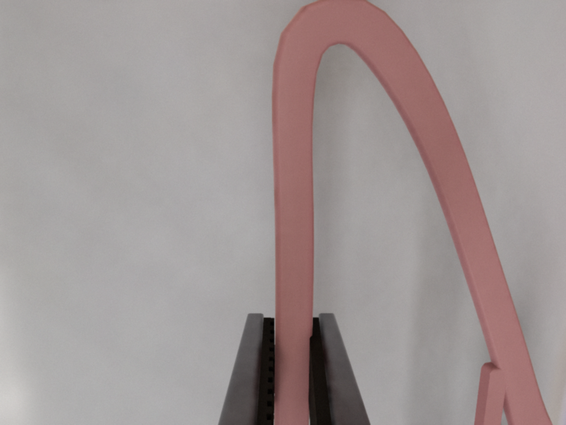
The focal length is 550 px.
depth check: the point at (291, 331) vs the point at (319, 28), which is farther the point at (291, 331)
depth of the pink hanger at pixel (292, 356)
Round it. 0.14 m
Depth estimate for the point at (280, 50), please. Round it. 0.12 m
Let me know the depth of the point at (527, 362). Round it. 0.17 m
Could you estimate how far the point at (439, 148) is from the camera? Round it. 0.14 m
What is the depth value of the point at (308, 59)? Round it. 0.12 m
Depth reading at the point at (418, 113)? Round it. 0.13 m
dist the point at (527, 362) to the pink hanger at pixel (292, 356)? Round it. 0.08 m
